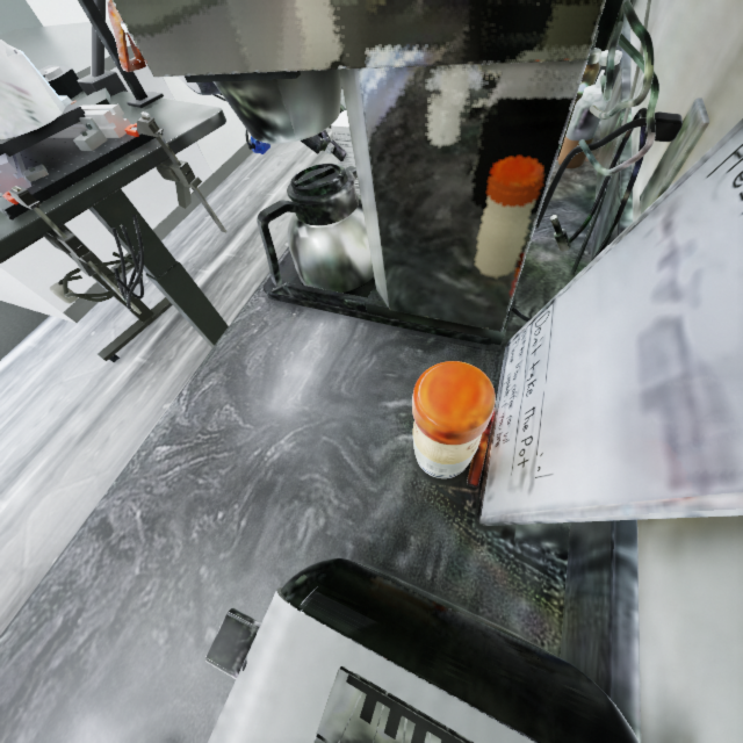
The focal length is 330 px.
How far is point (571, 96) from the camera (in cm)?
24.5
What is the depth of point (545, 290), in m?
0.56
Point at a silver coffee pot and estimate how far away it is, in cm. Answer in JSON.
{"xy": [317, 247], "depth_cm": 51.8}
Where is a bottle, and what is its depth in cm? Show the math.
Location: (451, 456)
Edges: (414, 447), (471, 458)
Span in the image = √((471 − 414)² + (458 − 447)²) = 58 px
Physical span ≈ 6.1 cm
Depth = focal length × physical span ÷ span in the image = 330 × 6.1 ÷ 58 = 34.7 cm
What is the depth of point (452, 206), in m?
0.35
